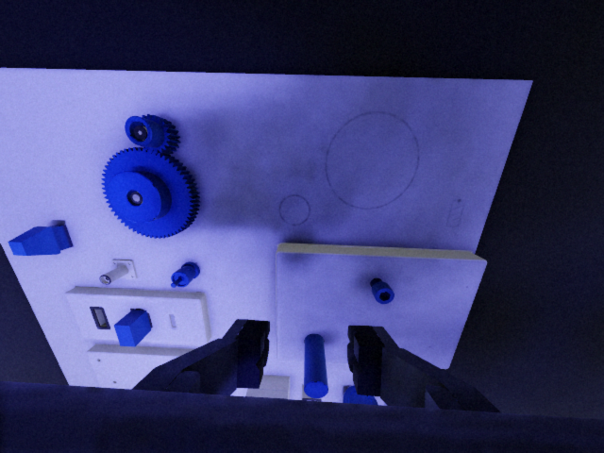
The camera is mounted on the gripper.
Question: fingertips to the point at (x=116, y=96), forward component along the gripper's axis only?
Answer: around 3.0 centimeters

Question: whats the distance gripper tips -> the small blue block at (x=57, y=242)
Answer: around 20.2 centimeters

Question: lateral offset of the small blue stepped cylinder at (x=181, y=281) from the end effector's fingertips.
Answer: left 9.7 centimeters

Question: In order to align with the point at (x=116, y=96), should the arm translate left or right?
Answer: left

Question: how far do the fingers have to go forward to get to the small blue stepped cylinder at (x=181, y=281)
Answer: around 5.4 centimeters

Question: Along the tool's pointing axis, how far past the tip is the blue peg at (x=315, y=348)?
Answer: around 5.5 centimeters

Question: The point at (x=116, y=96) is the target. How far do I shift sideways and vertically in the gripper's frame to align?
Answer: left 12.3 centimeters, up 13.5 centimeters

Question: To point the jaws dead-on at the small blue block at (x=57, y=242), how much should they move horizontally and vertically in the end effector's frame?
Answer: left 19.2 centimeters, up 3.9 centimeters

